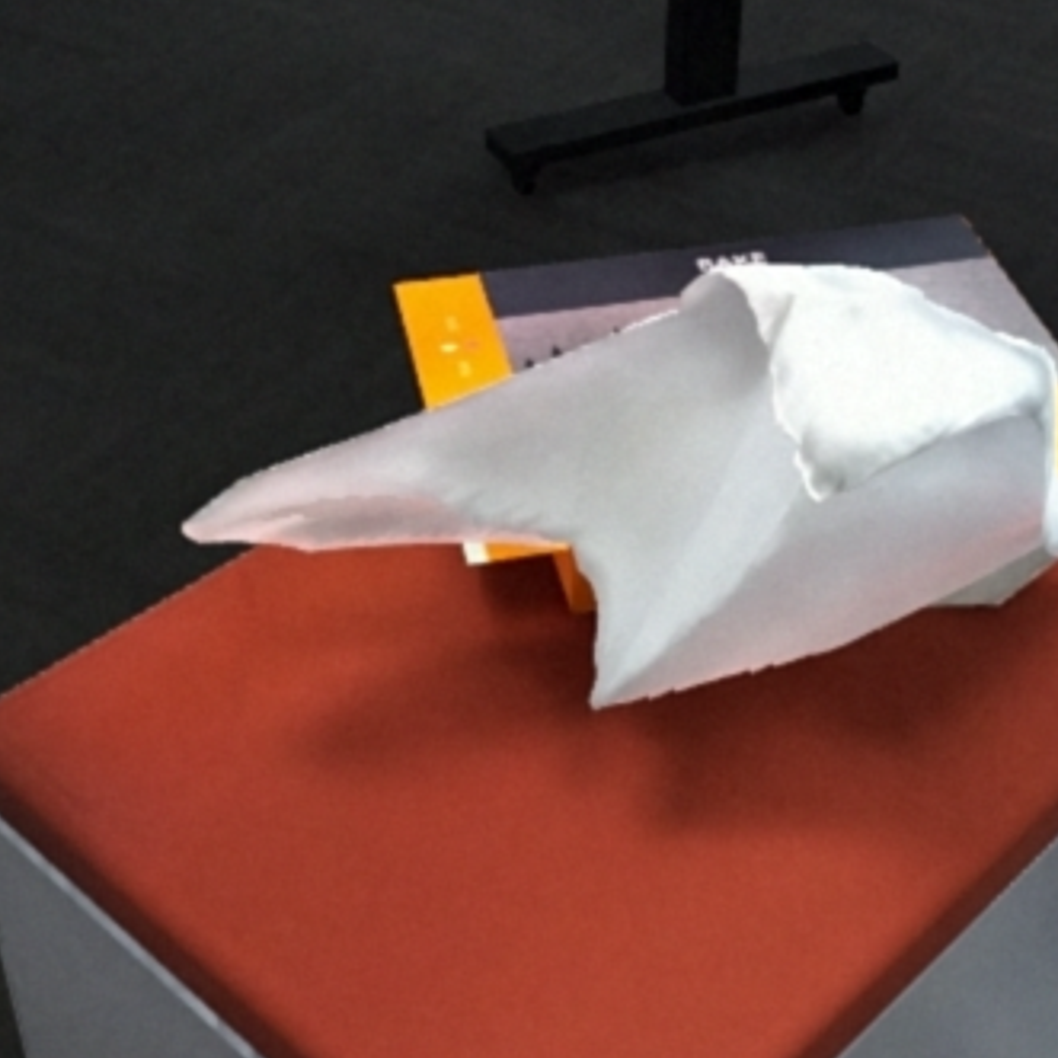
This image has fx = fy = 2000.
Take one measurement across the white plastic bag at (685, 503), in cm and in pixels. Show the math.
Physical size ≈ 15.4 cm
Edges: (636, 323), (732, 674)
Size in the image = √((732 - 636)² + (674 - 323)²) = 364 px
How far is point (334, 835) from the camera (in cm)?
86.2
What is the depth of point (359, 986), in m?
0.80
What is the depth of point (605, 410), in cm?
82.8
